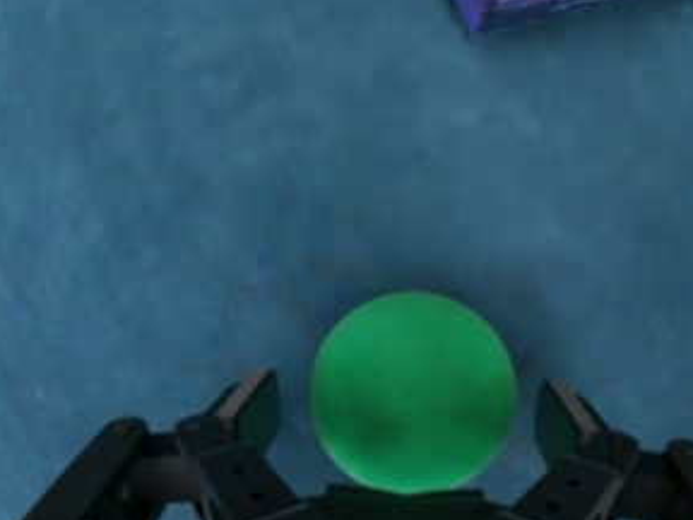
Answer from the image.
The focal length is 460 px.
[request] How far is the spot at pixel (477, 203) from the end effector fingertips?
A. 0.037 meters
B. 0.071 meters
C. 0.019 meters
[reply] B.
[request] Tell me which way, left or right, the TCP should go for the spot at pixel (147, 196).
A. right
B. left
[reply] B.
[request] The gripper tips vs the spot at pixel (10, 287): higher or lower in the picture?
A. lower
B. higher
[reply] A.
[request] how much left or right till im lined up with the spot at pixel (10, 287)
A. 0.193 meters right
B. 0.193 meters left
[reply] B.
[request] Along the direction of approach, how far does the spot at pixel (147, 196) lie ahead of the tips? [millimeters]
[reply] 20 millimeters
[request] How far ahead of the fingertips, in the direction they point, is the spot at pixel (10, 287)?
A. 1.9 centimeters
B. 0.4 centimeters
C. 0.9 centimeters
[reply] A.
